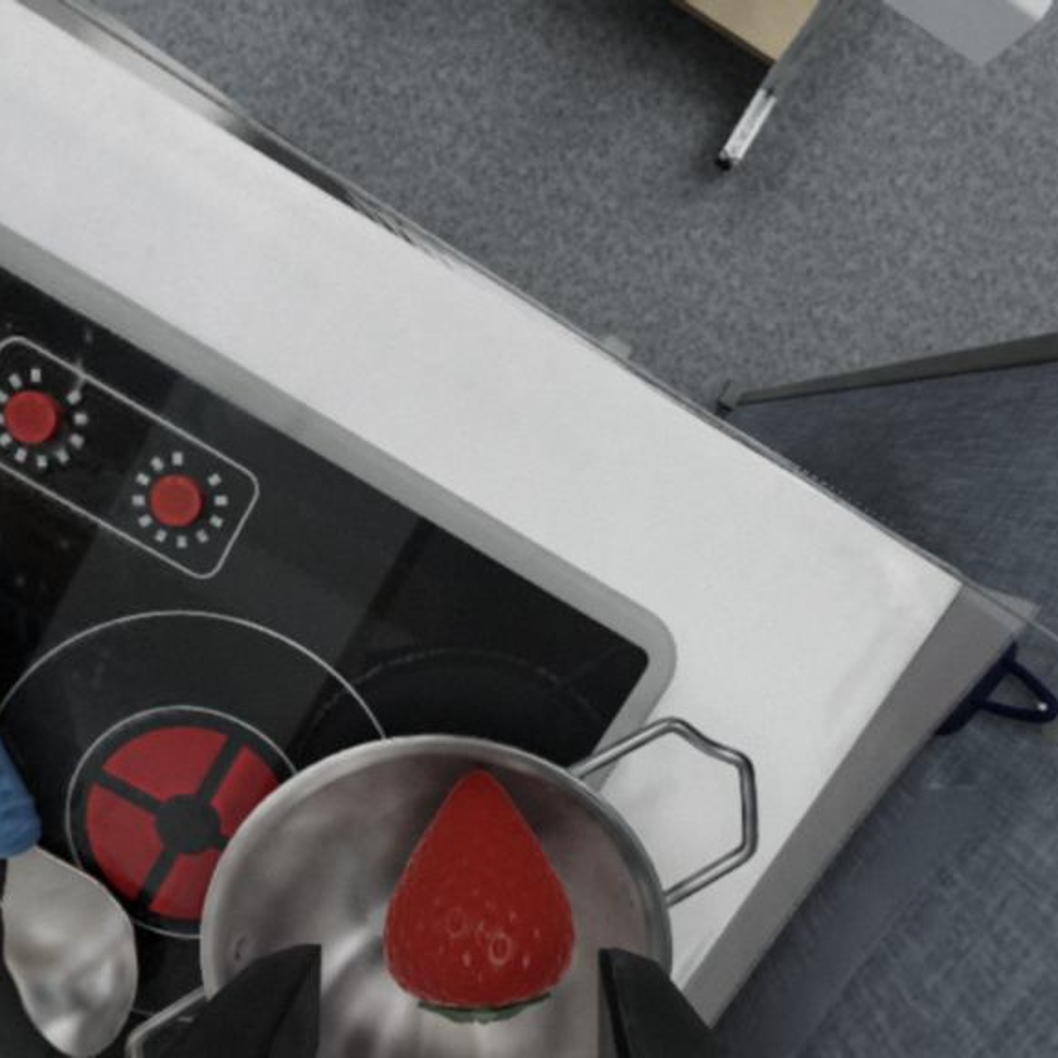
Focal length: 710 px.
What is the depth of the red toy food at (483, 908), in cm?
14.6
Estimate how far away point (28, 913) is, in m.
0.175
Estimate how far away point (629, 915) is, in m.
0.157
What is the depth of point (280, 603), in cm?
16.8
